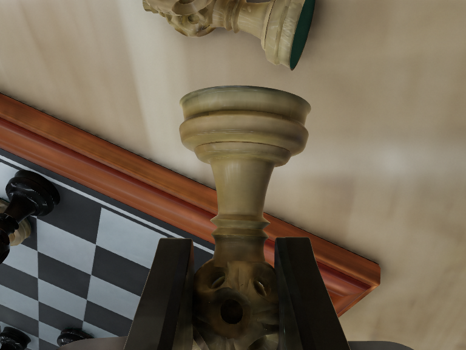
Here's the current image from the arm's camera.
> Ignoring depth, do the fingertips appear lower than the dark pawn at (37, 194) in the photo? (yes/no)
yes
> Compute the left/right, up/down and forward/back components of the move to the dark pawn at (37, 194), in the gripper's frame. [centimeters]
10.5 cm left / 3.6 cm down / 13.2 cm forward
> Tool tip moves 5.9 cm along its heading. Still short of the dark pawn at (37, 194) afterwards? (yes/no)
yes
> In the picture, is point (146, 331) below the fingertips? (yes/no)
yes
